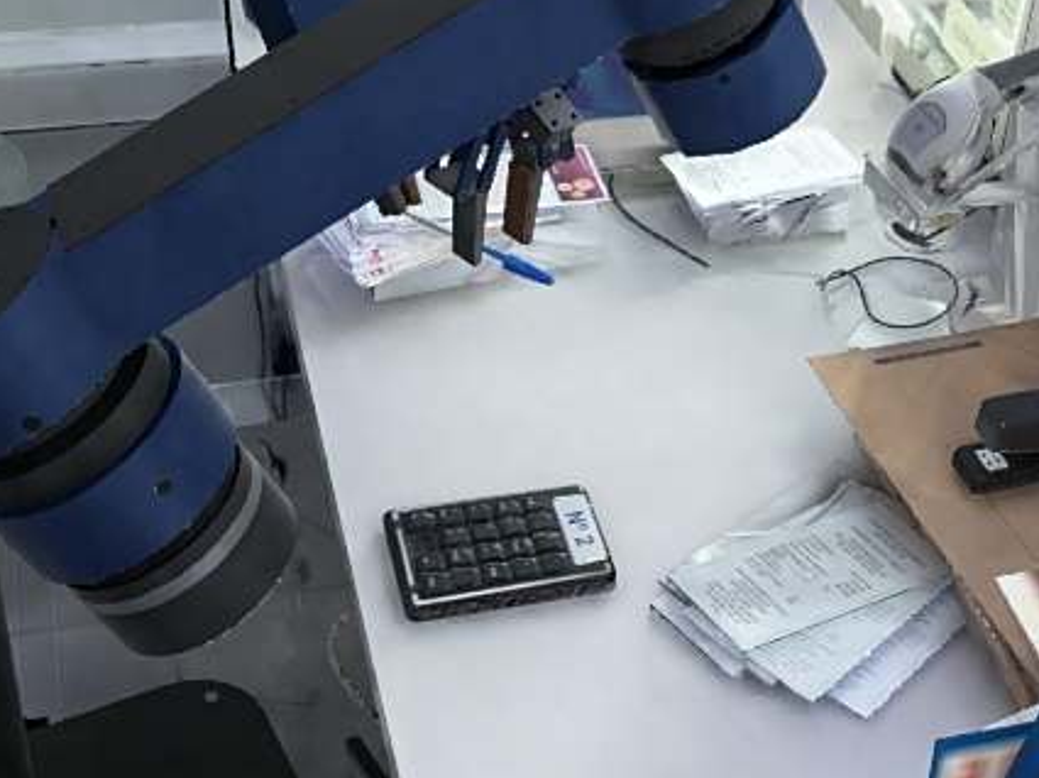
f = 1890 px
Estimate the true distance between the black number keypad seen at x=553, y=556 and the white paper slip seen at x=886, y=566. In m, please. Answer in JSON.
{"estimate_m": 0.22}
Length of the black number keypad seen at x=553, y=556 (longest side), in m? Answer in JSON.
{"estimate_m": 0.14}
what depth is the black number keypad seen at x=553, y=556 at
In m, please. Answer in JSON.
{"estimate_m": 1.24}
For the white paper slip seen at x=886, y=566 and the scanner stand seen at x=1015, y=253, which is farther from the camera? Answer in JSON.
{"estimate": "scanner stand"}
